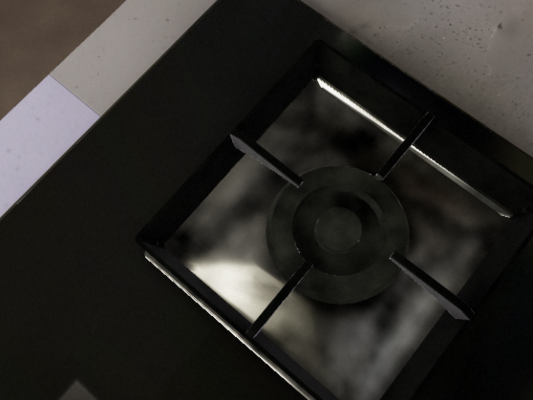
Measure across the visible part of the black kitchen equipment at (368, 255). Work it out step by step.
True size ~ 21.9 cm
Opposite edges: (217, 147), (467, 326)
Size in pixels = sqrt((467 - 217)**2 + (326 - 147)**2) = 307 px
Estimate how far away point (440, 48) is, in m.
0.472
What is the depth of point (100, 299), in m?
0.408
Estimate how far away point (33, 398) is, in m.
0.389
